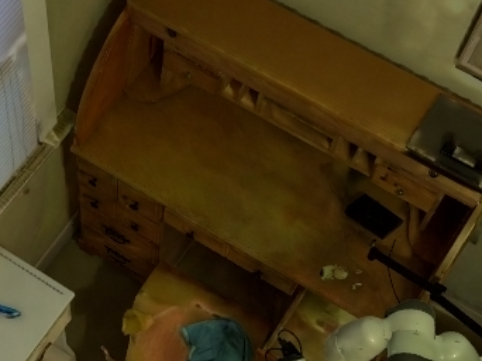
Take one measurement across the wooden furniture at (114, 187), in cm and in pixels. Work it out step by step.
True span ≈ 34.0 cm
Edges: (76, 165), (160, 214)
Apparent span = √((160 − 76)² + (214 − 165)²) = 97 px
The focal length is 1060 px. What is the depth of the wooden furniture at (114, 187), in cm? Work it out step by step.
Depth = focal length × true span ÷ apparent span = 1060 × 34.0 ÷ 97 = 371.5 cm
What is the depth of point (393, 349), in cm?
257.4
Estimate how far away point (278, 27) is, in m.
3.20
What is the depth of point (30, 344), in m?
3.31
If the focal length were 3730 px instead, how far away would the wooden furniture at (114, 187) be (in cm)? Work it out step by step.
Depth = focal length × true span ÷ apparent span = 3730 × 34.0 ÷ 97 = 1307.4 cm
